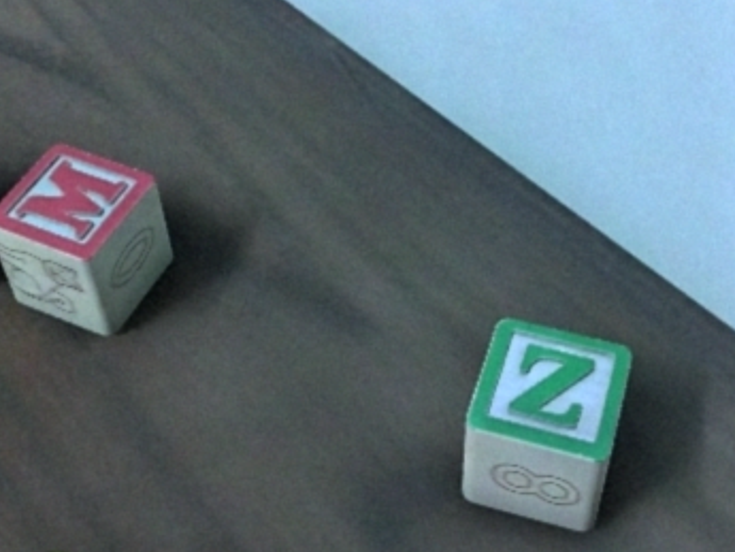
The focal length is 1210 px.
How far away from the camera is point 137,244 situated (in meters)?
0.300

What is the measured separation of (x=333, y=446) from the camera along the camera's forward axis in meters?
0.283

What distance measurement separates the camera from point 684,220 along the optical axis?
292mm

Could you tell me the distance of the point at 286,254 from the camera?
12.63 inches

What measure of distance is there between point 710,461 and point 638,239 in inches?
2.48

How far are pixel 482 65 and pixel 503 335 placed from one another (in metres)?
0.092

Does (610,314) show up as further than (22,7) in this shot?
No

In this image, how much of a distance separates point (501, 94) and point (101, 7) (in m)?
0.143

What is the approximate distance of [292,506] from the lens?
0.274 m

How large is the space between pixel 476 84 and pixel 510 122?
0.57 inches

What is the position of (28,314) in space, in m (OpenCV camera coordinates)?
(-0.085, 0.009, 0.311)

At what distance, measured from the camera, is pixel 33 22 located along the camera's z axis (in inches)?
15.18

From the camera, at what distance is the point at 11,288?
31.7 cm

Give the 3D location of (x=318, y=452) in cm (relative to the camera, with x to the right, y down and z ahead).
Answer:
(-1.1, 4.0, 28.2)

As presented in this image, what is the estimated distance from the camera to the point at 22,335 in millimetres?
307

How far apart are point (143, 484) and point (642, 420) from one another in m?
0.116

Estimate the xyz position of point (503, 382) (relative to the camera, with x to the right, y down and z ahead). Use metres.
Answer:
(0.029, 0.022, 0.257)

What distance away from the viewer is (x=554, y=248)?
1.047ft

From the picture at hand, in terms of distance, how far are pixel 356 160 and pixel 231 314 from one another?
0.204ft
